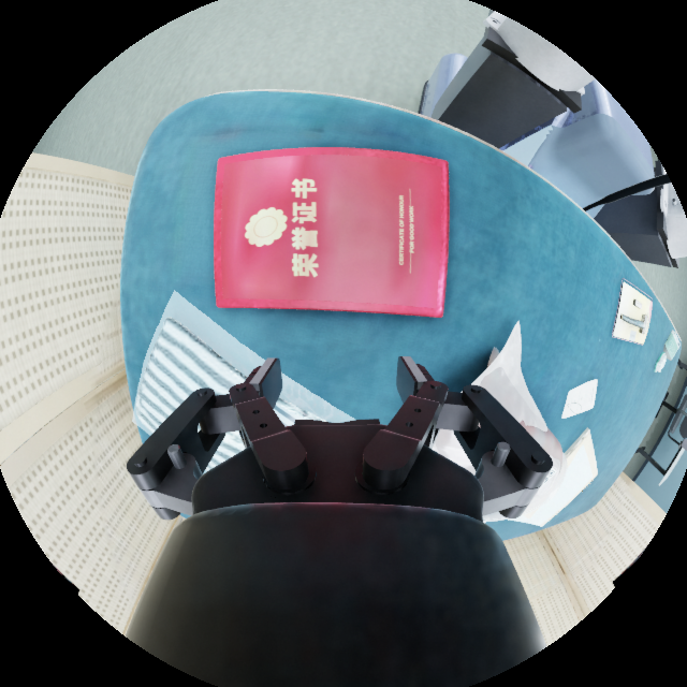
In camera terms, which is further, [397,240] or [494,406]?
[397,240]

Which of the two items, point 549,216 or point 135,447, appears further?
point 135,447

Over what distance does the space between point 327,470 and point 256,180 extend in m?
0.235

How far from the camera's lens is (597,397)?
0.937 ft

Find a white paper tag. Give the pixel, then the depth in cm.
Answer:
(583, 392), 27.5 cm

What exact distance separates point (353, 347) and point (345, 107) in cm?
24.9

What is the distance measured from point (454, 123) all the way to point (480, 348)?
1.509 feet

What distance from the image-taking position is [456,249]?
21.9 cm

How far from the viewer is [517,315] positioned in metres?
0.239

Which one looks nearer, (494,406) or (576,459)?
(494,406)

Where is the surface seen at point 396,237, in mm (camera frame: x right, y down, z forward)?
(47, -94, 208)

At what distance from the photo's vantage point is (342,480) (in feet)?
0.198

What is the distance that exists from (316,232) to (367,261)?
0.172 ft

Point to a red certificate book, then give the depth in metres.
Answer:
[268, 215], 0.200 metres

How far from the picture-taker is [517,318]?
0.241 m

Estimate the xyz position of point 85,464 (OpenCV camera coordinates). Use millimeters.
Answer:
(-495, 232, 257)

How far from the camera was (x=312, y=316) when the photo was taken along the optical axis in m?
0.240

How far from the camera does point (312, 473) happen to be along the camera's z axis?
62 mm

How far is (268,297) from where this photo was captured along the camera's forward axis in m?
0.224
